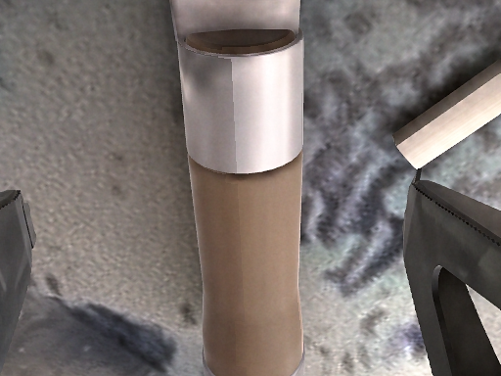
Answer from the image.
<question>Is the surface at (173, 167) within 2 cm of the gripper's line of approach?</question>
<answer>No.</answer>
<question>From the jaws, how far left or right is the pale wooden strip? Reply in plain English.</question>
<answer>It comes to 7.3 cm to the right.</answer>
<question>Tool tip moves 8.8 cm along its heading. Still short of the surface at (299, 358) afterwards?</question>
<answer>No.</answer>
